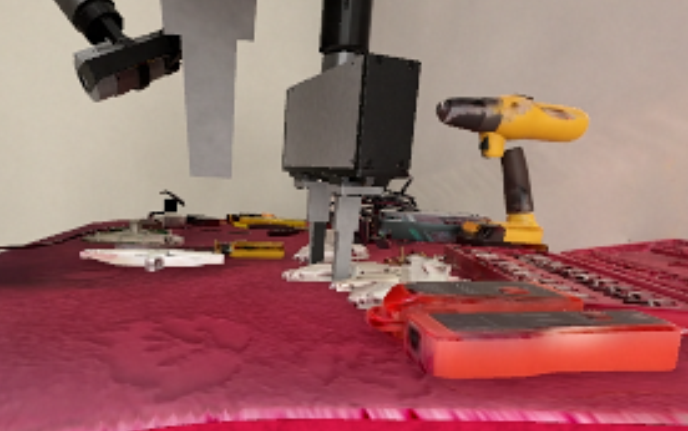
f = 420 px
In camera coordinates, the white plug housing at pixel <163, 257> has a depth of 13.7 inches.
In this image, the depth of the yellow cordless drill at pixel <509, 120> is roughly 22.2 inches.
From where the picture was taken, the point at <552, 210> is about 31.8 inches away.
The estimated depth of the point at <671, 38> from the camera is 24.9 inches.
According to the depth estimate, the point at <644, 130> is 25.8 inches from the camera.
